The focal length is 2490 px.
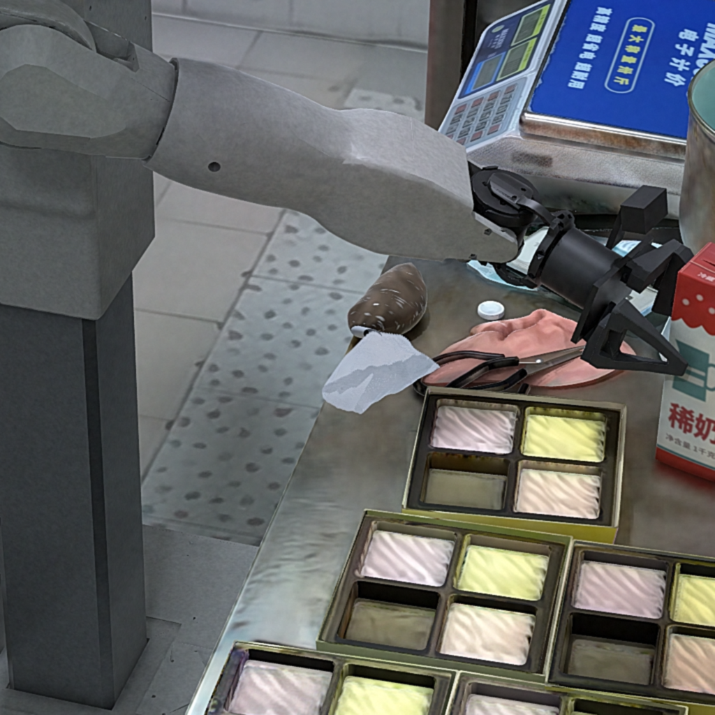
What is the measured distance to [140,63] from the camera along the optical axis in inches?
80.77

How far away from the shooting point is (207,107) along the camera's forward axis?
2054 millimetres

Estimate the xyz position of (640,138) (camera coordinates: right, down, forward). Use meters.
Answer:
(0.276, -0.213, 2.429)

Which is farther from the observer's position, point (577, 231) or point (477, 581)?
point (577, 231)

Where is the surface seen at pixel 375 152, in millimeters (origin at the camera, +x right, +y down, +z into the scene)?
(15, -173, 2103)

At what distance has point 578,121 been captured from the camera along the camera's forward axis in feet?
8.010

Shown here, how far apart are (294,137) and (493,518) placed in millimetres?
357

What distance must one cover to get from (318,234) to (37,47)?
1.963 meters

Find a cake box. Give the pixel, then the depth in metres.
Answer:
[661, 613], 1.966 metres

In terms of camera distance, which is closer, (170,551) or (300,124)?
(300,124)

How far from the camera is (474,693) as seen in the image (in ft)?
6.216

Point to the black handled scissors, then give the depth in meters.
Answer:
(492,359), 2.292 meters

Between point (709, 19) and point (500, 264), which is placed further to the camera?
point (709, 19)

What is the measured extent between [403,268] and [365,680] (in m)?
0.568

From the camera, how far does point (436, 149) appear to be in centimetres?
214.8

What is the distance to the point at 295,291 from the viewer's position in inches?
150.42

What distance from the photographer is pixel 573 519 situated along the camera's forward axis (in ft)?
6.756

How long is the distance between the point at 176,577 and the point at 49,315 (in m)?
0.552

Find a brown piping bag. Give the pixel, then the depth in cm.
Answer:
[384,316], 231.2 cm

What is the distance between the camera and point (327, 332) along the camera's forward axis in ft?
12.249
